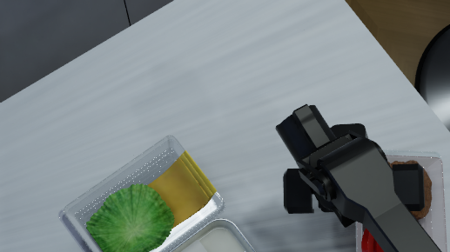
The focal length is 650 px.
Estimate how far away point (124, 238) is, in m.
0.930
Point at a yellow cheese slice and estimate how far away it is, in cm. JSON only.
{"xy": [179, 196], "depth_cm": 96.1}
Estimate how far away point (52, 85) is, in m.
1.022
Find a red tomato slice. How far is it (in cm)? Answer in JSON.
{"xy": [366, 244], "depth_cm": 94.5}
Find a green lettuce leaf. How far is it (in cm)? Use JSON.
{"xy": [127, 218], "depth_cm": 94.0}
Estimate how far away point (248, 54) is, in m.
1.075
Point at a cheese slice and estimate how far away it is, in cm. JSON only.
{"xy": [206, 179], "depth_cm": 92.9}
